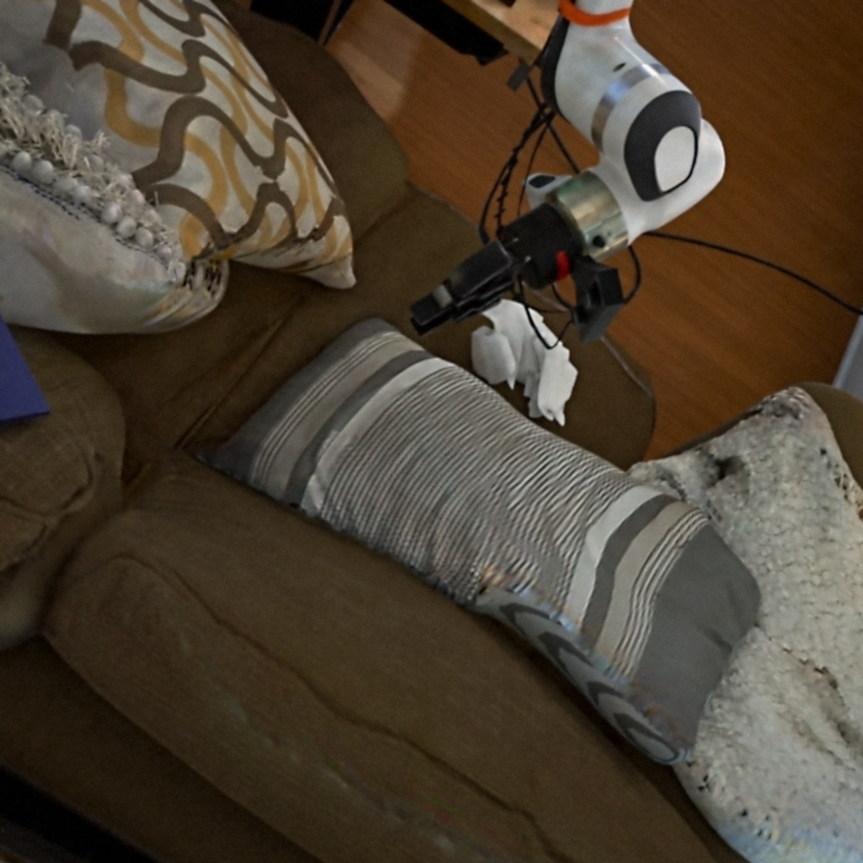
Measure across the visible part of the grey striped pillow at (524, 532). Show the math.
True size ≈ 60.1 cm
Edges: (291, 378), (727, 666)
Apparent size = √((727 − 291)² + (666 − 378)²) = 523 px
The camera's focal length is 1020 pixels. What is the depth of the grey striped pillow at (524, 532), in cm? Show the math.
Depth = focal length × true size ÷ apparent size = 1020 × 60.1 ÷ 523 = 117.2 cm
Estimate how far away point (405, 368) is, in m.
1.240
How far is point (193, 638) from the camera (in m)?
0.742
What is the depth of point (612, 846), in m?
0.857
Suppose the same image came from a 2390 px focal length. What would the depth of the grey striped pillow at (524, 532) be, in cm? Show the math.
Depth = focal length × true size ÷ apparent size = 2390 × 60.1 ÷ 523 = 274.6 cm
